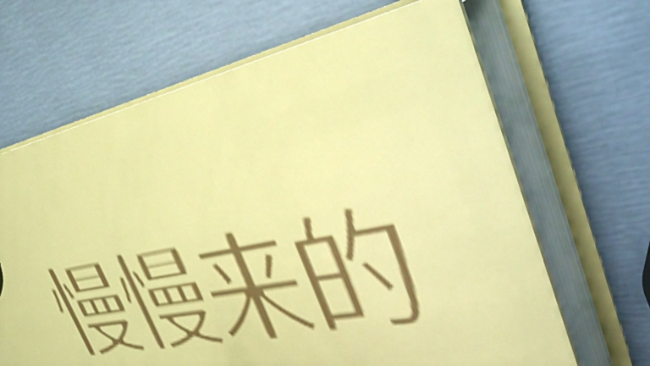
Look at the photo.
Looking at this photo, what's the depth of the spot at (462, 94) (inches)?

about 3.7 inches

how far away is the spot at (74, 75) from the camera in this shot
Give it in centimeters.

about 17.0 centimeters

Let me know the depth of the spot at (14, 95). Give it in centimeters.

about 18.2 centimeters

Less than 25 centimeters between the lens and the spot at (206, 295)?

yes

